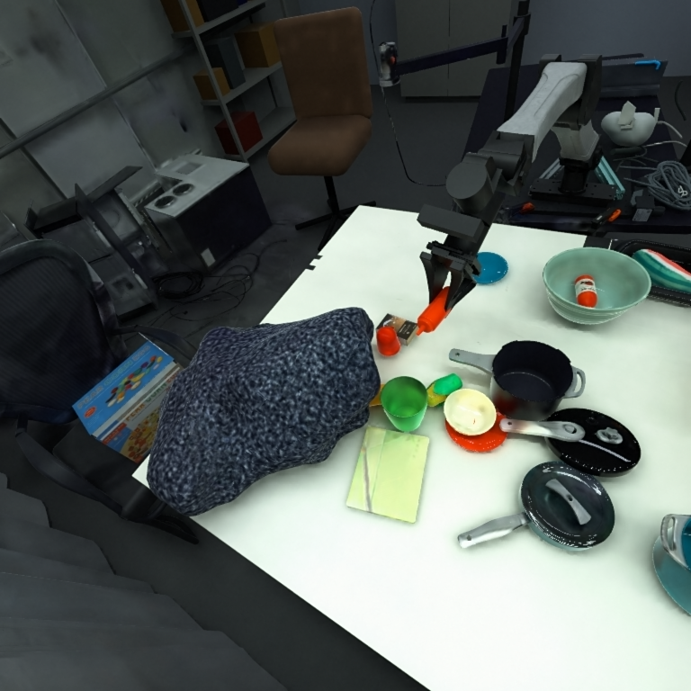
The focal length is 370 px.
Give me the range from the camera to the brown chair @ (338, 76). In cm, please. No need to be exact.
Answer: The estimated depth of the brown chair @ (338, 76) from the camera is 192 centimetres.
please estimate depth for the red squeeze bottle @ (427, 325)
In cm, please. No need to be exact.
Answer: The red squeeze bottle @ (427, 325) lies at roughly 63 centimetres from the camera.
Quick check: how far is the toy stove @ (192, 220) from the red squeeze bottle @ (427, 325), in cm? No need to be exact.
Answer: Measured in 3D, the distance from the toy stove @ (192, 220) to the red squeeze bottle @ (427, 325) is 194 centimetres.
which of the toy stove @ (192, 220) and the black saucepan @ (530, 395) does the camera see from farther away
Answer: Of the toy stove @ (192, 220) and the black saucepan @ (530, 395), the more remote from the camera is the toy stove.
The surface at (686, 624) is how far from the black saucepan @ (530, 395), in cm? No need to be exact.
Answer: The black saucepan @ (530, 395) and the surface at (686, 624) are 33 centimetres apart.
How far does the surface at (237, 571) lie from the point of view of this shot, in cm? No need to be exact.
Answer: From the viewpoint of this photo, the surface at (237, 571) is 127 centimetres away.
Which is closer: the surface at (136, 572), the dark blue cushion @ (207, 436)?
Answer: Comparing the surface at (136, 572) with the dark blue cushion @ (207, 436), the nearer to the camera is the dark blue cushion @ (207, 436).
